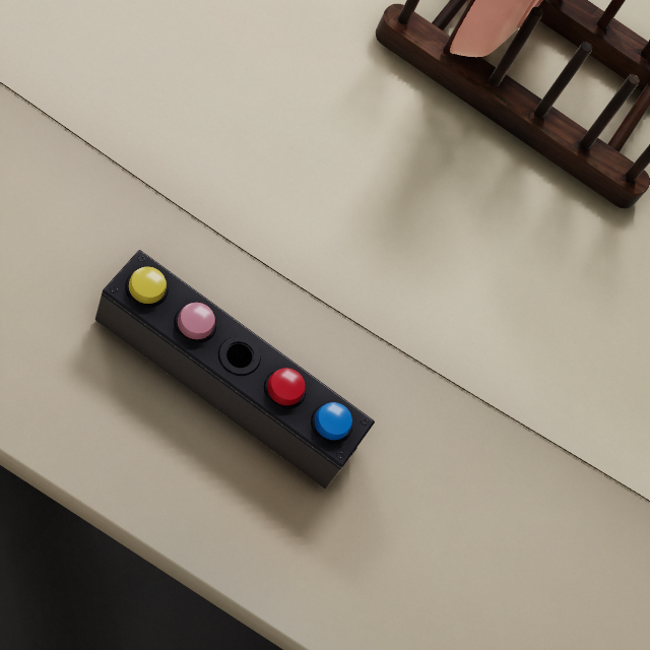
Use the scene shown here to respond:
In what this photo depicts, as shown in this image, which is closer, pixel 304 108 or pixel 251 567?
pixel 251 567

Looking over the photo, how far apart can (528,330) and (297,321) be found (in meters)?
0.154

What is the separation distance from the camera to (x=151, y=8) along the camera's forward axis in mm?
963

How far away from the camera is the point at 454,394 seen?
0.897m

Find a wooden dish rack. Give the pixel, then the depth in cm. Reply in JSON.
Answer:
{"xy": [494, 99], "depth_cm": 97.7}

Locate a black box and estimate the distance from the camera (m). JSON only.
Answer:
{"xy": [277, 386], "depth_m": 0.814}

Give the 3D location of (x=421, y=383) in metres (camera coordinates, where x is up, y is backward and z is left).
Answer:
(-0.036, -0.894, -0.060)

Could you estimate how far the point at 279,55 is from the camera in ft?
3.192

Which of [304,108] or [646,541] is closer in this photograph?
[646,541]

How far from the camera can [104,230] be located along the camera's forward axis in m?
0.884

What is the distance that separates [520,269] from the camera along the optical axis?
3.109ft

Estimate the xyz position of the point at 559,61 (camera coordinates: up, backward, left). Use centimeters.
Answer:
(18.9, -103.3, -16.8)

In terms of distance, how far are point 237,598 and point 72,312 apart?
0.643 ft

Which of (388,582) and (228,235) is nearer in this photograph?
(388,582)

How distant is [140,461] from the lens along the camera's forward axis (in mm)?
827

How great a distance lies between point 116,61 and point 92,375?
0.223m

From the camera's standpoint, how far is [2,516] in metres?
1.590

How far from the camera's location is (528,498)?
879 millimetres

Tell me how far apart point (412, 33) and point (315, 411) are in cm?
30.4
